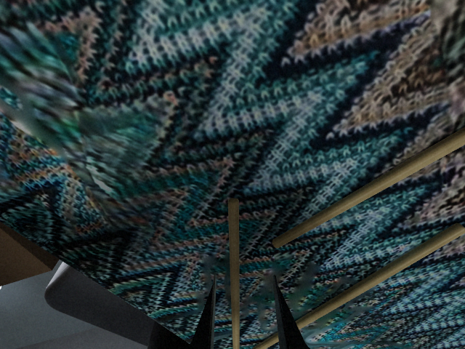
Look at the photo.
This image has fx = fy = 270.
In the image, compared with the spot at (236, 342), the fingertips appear higher.
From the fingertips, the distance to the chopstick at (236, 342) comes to 16 centimetres.
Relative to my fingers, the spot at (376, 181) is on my right.
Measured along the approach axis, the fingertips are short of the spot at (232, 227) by 4 centimetres.
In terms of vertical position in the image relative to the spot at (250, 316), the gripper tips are further up.
